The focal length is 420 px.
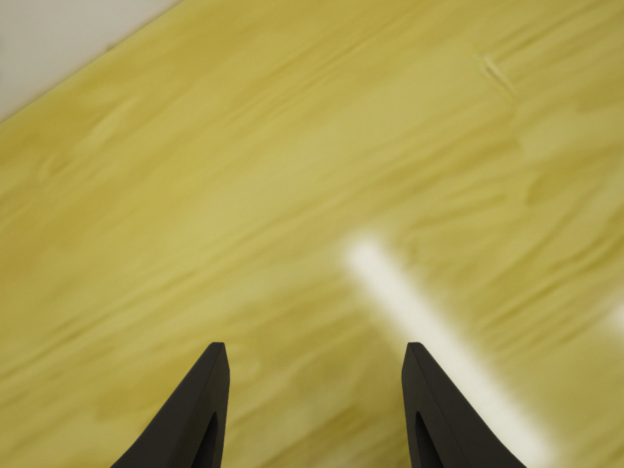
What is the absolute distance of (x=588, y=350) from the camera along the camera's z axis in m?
0.182

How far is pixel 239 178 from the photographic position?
0.233m

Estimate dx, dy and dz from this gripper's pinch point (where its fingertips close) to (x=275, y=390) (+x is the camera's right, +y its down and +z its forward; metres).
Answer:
(-0.019, 0.045, 0.099)

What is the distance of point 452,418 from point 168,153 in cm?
21.8

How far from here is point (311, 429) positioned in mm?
196

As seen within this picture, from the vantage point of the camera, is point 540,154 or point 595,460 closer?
point 595,460

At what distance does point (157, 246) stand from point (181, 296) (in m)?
0.032

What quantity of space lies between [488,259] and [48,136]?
270 millimetres

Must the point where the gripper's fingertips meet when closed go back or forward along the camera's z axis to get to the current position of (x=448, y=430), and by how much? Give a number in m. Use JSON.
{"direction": "back", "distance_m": 0.032}

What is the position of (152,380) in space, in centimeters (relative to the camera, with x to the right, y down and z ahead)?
(-8.3, 7.6, 21.6)

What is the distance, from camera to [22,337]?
23.6 centimetres

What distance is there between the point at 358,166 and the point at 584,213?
0.357ft

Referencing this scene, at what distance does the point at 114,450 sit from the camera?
211mm

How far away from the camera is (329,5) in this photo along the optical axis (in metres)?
0.248

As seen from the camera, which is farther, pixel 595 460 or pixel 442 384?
pixel 595 460

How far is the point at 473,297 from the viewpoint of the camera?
0.196 metres

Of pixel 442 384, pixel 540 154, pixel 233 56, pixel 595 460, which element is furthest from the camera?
pixel 233 56

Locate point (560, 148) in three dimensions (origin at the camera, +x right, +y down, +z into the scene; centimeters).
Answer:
(12.1, -4.2, 20.4)

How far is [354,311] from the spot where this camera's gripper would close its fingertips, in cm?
10.2

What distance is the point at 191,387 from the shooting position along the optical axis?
0.271 feet

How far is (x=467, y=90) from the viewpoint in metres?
0.220

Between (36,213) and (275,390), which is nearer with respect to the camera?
(275,390)

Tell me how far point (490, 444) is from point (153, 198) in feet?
0.712

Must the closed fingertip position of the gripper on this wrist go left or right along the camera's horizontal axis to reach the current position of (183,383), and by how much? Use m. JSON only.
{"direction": "left", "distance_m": 0.027}

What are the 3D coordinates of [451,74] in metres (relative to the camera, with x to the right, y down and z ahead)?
(0.074, -0.086, 0.224)

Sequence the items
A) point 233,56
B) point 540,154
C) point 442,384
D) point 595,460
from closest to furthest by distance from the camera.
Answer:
1. point 442,384
2. point 595,460
3. point 540,154
4. point 233,56

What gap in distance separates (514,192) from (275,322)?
13.4 centimetres
